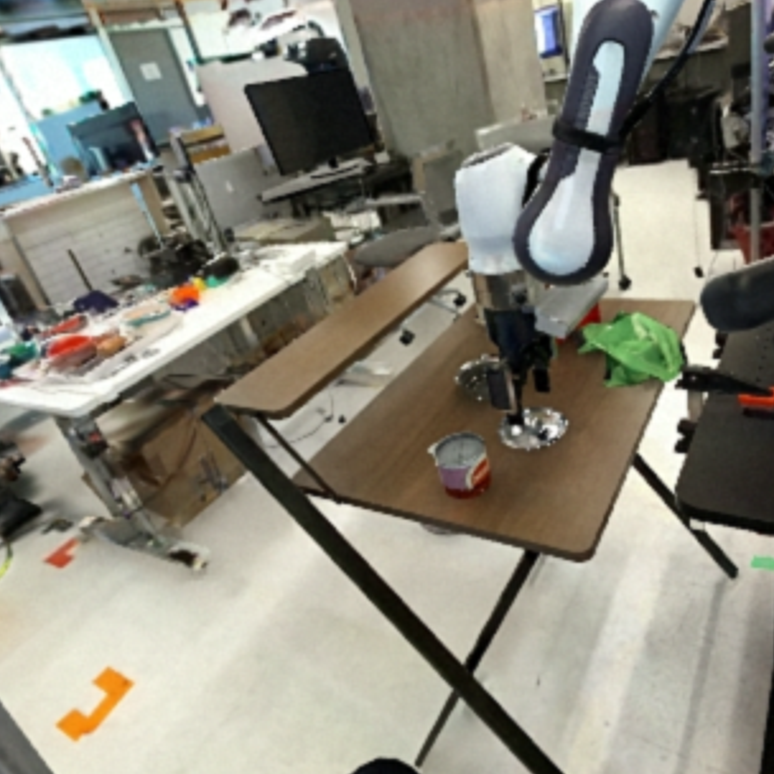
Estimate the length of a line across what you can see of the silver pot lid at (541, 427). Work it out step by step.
Actual size ≈ 9.3 cm
Edge pixels: (499, 427), (565, 427)
Size in pixels = 565 - 499 = 66 px
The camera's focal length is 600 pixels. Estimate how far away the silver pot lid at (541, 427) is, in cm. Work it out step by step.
Depth = focal length × actual size / size in pixels = 600 × 9.3 / 66 = 84.5 cm
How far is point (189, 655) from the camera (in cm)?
150.8
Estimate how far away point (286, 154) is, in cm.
234.7
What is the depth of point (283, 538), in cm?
182.5
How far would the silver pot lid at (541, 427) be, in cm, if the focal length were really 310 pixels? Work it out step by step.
Depth = focal length × actual size / size in pixels = 310 × 9.3 / 66 = 43.7 cm
